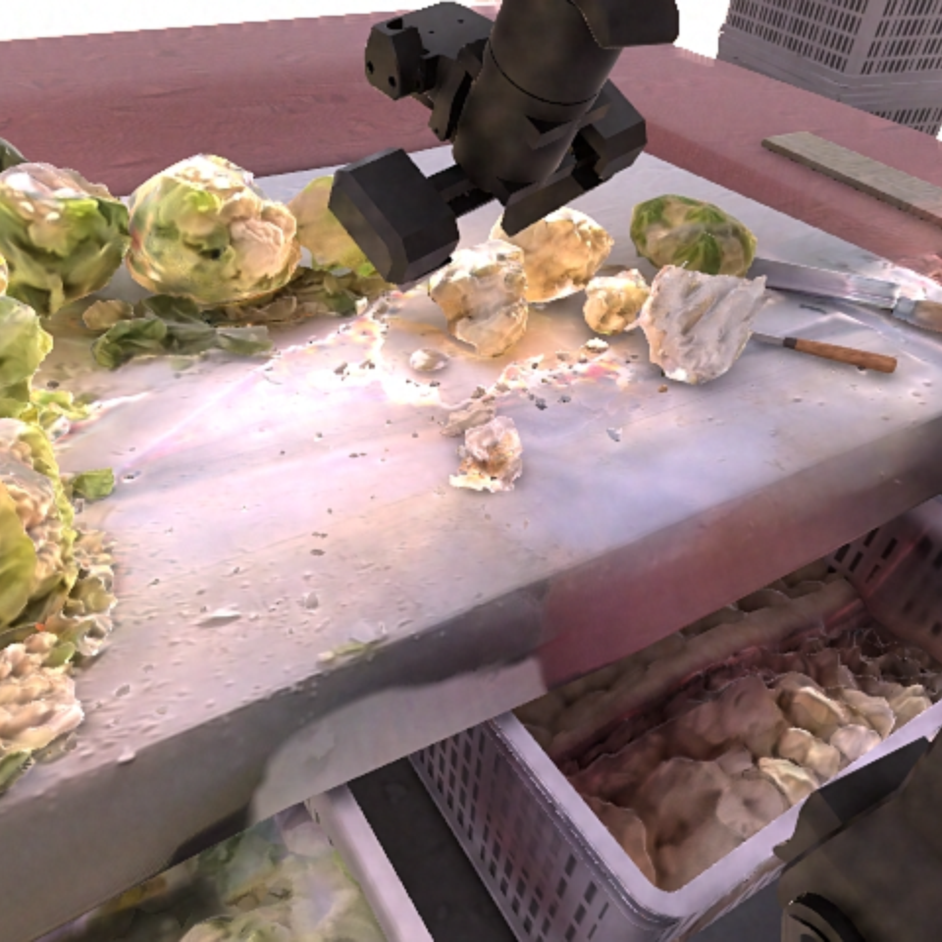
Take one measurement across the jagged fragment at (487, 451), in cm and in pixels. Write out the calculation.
True span: about 5.4 cm
Endpoints: (484, 488), (491, 421)
Span in pixels = sqrt((491 - 484)^2 + (488 - 421)^2) = 67 px
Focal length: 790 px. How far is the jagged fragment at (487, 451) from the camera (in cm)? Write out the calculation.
Depth = focal length * true span / span in pixels = 790 * 5.4 / 67 = 63.7 cm
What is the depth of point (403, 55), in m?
0.386
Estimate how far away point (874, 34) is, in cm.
170.8
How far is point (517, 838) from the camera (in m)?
0.640
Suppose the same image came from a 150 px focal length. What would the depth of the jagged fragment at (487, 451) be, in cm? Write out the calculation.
Depth = focal length * true span / span in pixels = 150 * 5.4 / 67 = 12.1 cm
